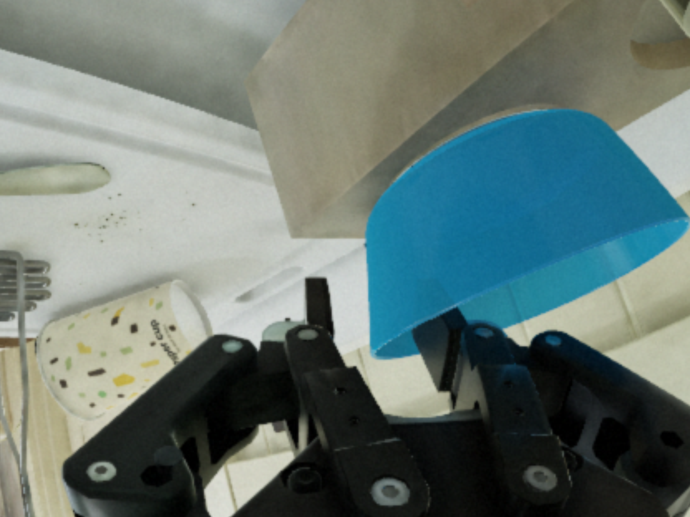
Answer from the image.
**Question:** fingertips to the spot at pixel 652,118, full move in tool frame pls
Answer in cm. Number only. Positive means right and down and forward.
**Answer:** (20.4, -6.7, 11.6)

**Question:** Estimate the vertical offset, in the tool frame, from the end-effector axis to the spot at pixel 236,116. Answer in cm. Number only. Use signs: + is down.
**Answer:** -5.2

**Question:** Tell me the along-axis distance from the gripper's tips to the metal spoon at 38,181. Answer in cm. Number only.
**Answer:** 4.2

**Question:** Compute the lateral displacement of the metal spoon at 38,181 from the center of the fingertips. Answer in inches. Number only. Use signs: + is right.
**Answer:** -5.2

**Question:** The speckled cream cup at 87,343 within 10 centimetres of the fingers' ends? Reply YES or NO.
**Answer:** NO

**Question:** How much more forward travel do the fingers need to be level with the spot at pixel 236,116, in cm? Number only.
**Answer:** 13.1

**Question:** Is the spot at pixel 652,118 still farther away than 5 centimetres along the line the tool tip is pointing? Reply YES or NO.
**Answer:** YES

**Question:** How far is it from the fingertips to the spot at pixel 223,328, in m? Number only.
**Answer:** 0.357

